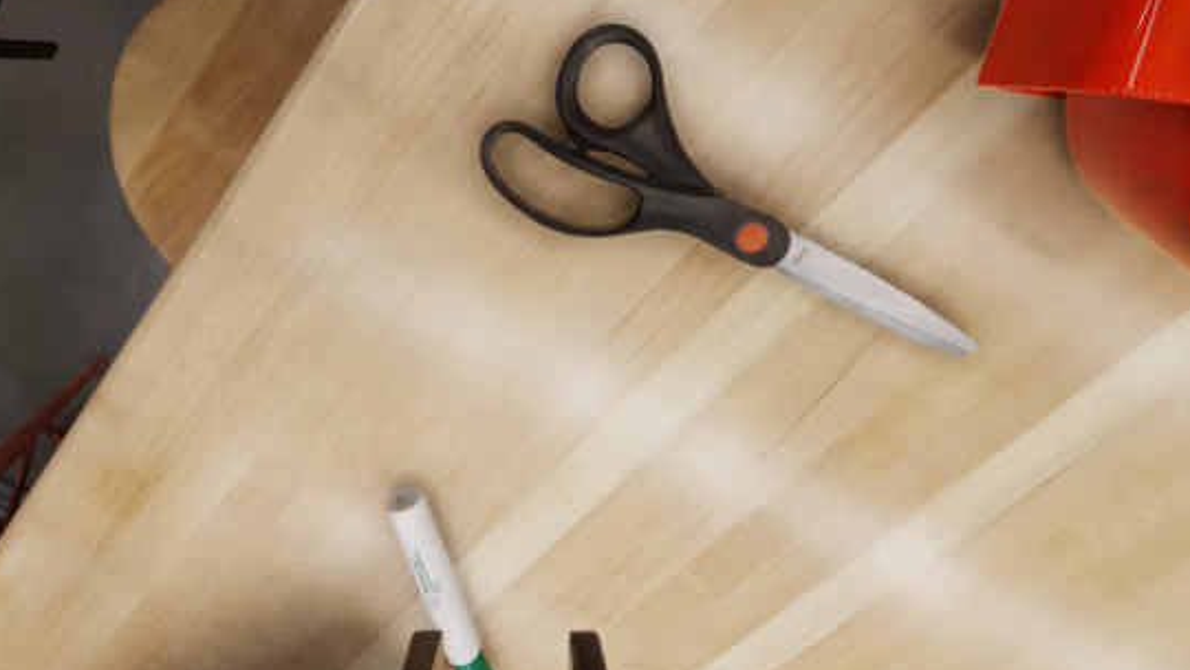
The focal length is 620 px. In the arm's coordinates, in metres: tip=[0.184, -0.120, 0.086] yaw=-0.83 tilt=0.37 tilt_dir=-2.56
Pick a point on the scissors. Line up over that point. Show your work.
Scissors: pixel (668, 199)
Going straight down, the gripper lands at: (529, 401)
Gap right in the picture ≈ 0.048 m
Gap up in the picture ≈ 0.090 m
Picture right, in the arm's axes = (cos(yaw), sin(yaw)) = (cos(-0.83), sin(-0.83)) = (0.675, -0.738)
Picture up, in the arm's axes = (-sin(yaw), cos(yaw)) = (0.738, 0.675)
Move = gap right × picture right + gap up × picture up = 0.048 × (0.675, -0.738) + 0.090 × (0.738, 0.675) = (0.099, 0.025) m
New position = tip + move = (0.184, -0.120) + (0.099, 0.025) = (0.283, -0.095) m
Length of the move = √(0.099² + 0.025²) = 0.102 m
Lined up already (within 0.02 m)? 0.102 ≥ 0.02, so no
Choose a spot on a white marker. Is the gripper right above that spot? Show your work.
White marker: pixel (446, 596)
Going straight down, the gripper lands at: (529, 401)
Gap right in the picture ≈ -0.037 m
Gap up in the picture ≈ -0.092 m
Picture right, in the arm's axes = (cos(yaw), sin(yaw)) = (cos(-0.83), sin(-0.83)) = (0.675, -0.738)
Picture up, in the arm's axes = (-sin(yaw), cos(yaw)) = (0.738, 0.675)
Move = gap right × picture right + gap up × picture up = -0.037 × (0.675, -0.738) + (-0.092) × (0.738, 0.675) = (-0.093, -0.035) m
New position = tip + move = (0.184, -0.120) + (-0.093, -0.035) = (0.091, -0.155) m
Length of the move = √((-0.093)² + (-0.035)²) = 0.099 m
Lined up (within 0.02 m)? 0.099 ≥ 0.02, so no
